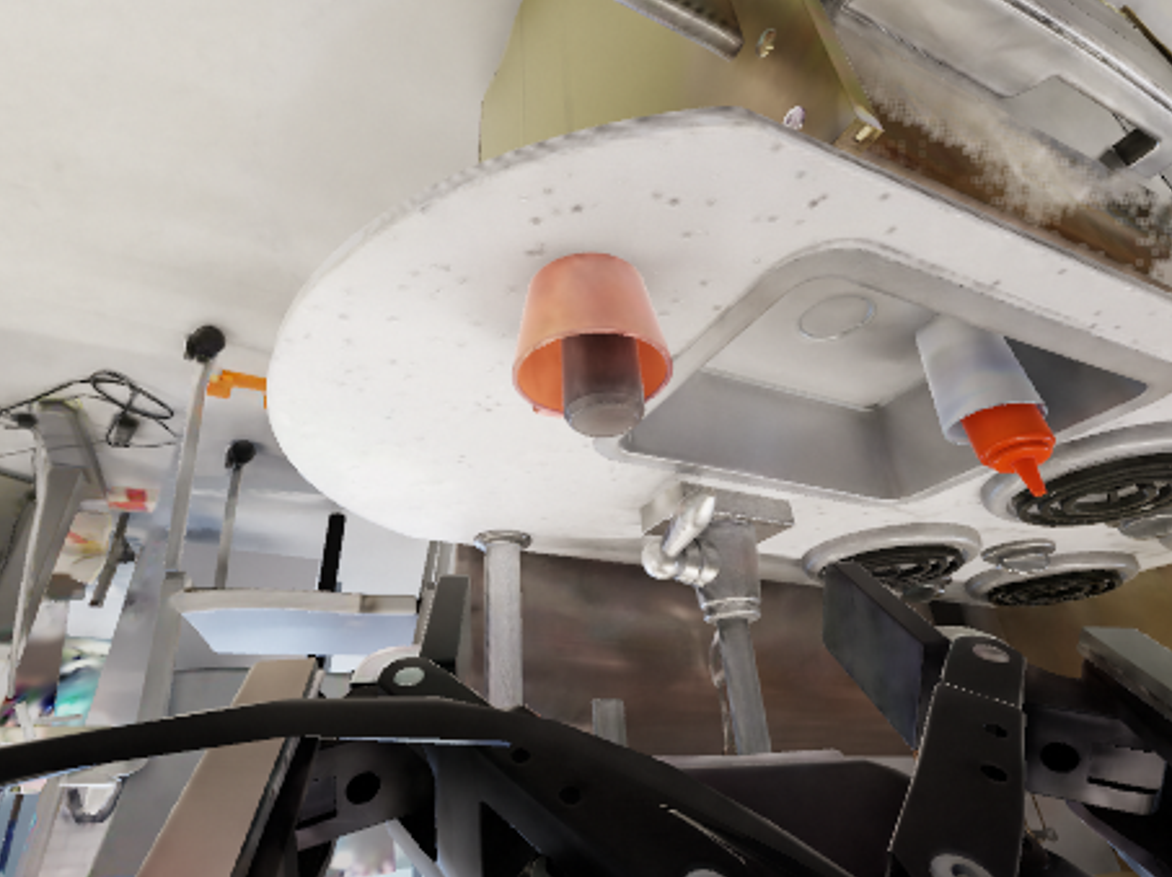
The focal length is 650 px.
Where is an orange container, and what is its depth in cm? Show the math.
Location: (575, 293)
Endpoints: (517, 345), (656, 319)
Span in pixels = sqrt((656 - 517)**2 + (345 - 319)**2) = 141 px
Physical span ~ 4.8 cm
Distance = focal length * physical span / span in pixels = 650 * 4.8 / 141 = 22.1 cm
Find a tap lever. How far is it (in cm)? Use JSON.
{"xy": [702, 503], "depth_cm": 36.5}
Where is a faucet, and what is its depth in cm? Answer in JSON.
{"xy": [746, 686], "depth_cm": 37.2}
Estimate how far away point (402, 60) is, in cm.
74.8
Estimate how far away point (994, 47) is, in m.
0.30
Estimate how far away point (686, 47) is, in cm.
31.4
